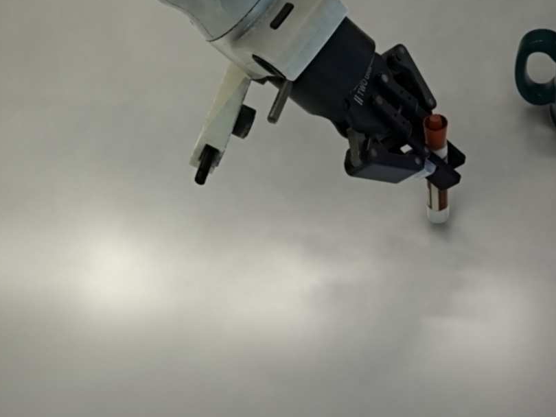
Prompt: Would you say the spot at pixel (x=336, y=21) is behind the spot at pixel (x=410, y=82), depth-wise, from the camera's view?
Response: No

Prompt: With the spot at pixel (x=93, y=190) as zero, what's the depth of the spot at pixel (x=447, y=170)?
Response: -152 mm

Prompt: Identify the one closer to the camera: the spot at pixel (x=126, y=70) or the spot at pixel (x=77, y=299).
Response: The spot at pixel (x=77, y=299)

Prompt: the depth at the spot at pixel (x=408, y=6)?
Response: 1190 mm

